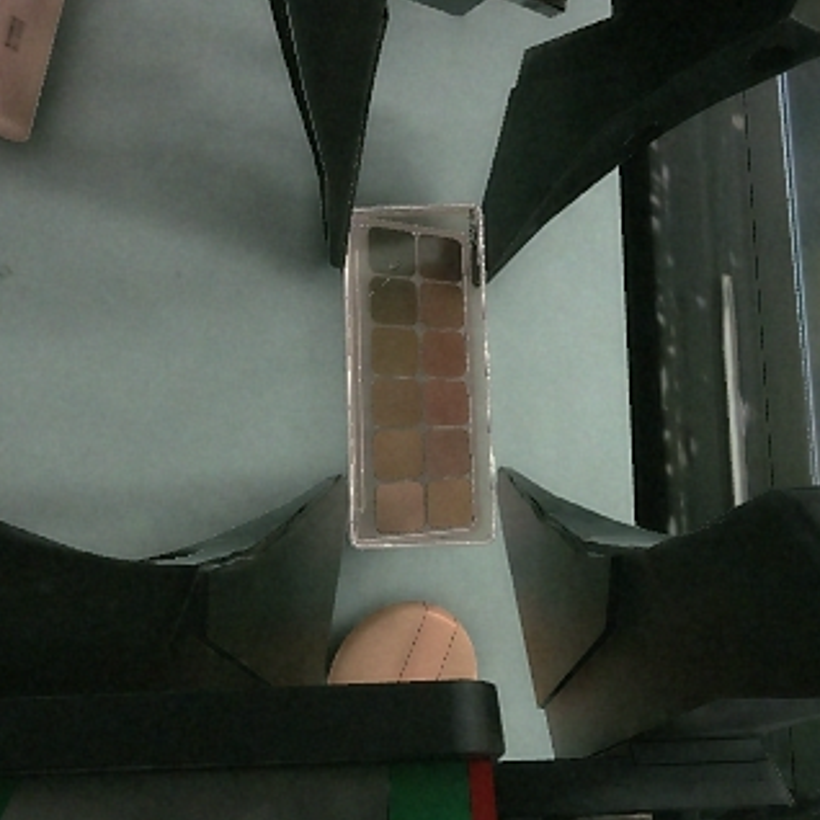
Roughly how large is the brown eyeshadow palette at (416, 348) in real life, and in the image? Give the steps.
Physical span ≈ 12.5 cm
Edges: (412, 203), (423, 546)
Span in pixels = √((423 - 412)² + (546 - 203)²) = 343 px
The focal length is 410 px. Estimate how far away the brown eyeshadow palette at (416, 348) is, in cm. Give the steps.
Distance = focal length · physical span / span in pixels = 410 · 12.5 / 343 = 14.9 cm
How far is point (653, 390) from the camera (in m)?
0.221
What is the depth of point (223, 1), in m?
0.156
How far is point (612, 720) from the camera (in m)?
0.063
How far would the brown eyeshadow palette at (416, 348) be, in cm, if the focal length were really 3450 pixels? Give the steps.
Distance = focal length · physical span / span in pixels = 3450 · 12.5 / 343 = 125.7 cm
